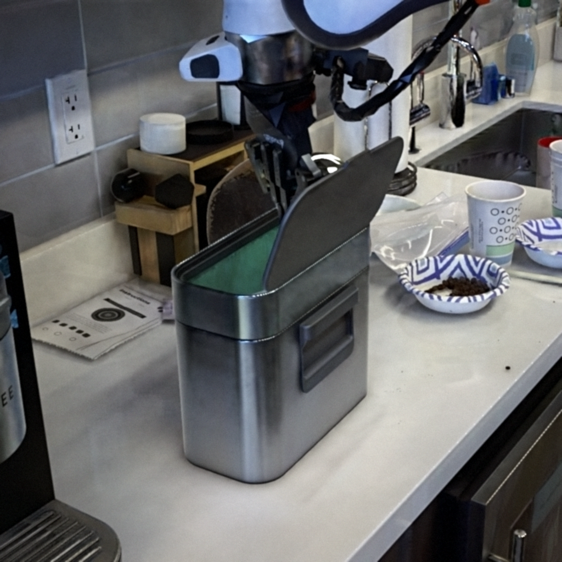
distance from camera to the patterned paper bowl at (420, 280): 1.5 metres.
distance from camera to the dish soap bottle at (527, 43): 2.4 metres.
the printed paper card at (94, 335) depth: 1.4 metres.
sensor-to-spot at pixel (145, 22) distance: 1.5 metres.
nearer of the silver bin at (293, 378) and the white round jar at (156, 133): The silver bin.
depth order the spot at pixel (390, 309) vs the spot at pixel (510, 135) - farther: The spot at pixel (510, 135).
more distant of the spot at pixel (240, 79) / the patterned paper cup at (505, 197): The patterned paper cup at (505, 197).
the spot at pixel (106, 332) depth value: 1.4 metres.
